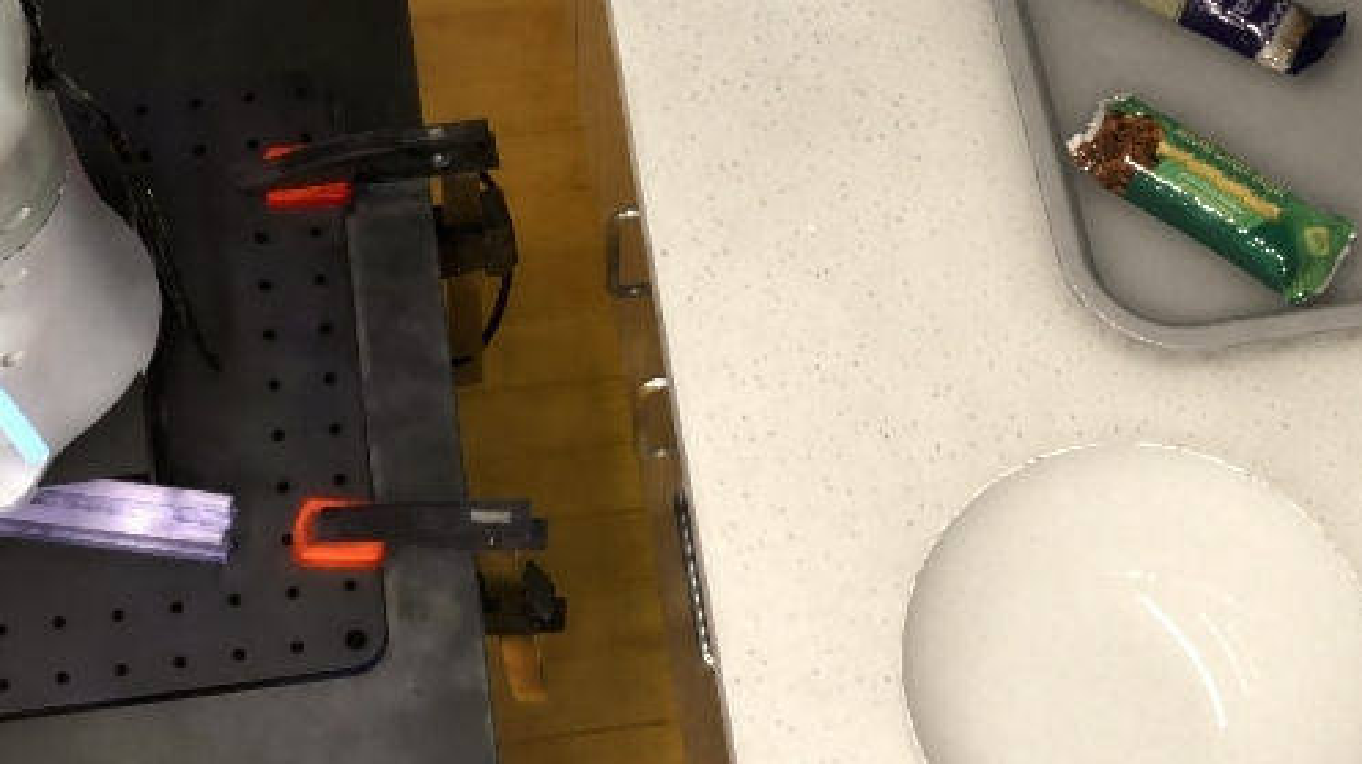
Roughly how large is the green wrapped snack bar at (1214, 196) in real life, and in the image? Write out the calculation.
Real size ≈ 13.1 cm
Edge pixels: (1093, 123), (1335, 270)
Apparent size = √((1335 − 1093)² + (270 − 123)²) = 283 px
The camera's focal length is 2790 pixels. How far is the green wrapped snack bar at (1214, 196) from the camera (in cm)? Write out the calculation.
Distance = focal length × real size / apparent size = 2790 × 13.1 / 283 = 129.1 cm
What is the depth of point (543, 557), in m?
2.14
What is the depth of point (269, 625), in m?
1.22
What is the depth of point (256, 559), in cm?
123.5
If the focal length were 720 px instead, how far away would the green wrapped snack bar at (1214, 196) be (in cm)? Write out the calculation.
Distance = focal length × real size / apparent size = 720 × 13.1 / 283 = 33.3 cm
